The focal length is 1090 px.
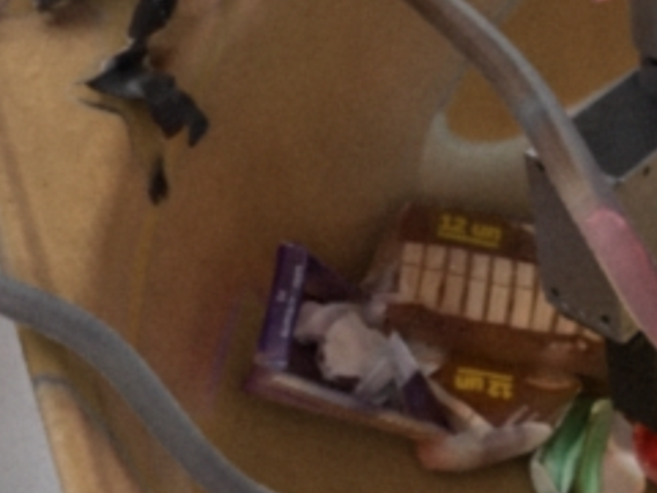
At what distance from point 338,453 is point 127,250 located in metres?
0.176

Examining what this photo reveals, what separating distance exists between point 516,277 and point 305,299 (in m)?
0.121

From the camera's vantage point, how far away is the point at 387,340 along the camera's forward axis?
0.614 meters

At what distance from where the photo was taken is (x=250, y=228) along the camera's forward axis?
0.604m

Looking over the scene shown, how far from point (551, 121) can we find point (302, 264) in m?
0.228

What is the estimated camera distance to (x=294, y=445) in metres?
0.585

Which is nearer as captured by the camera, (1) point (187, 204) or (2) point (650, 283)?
(2) point (650, 283)

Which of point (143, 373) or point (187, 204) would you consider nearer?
point (143, 373)

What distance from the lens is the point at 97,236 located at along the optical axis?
474mm

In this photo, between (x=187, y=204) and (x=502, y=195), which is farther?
(x=502, y=195)

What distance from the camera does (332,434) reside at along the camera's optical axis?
60.1 centimetres

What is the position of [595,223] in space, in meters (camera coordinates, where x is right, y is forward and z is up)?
(0.087, 0.358, 0.007)

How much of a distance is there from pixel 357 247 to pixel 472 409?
11.9cm

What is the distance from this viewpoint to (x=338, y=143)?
0.632 meters

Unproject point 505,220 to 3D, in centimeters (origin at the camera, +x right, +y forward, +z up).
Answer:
(10.3, 64.0, 1.5)

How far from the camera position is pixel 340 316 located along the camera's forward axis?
607 millimetres

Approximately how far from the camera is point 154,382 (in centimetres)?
42.5
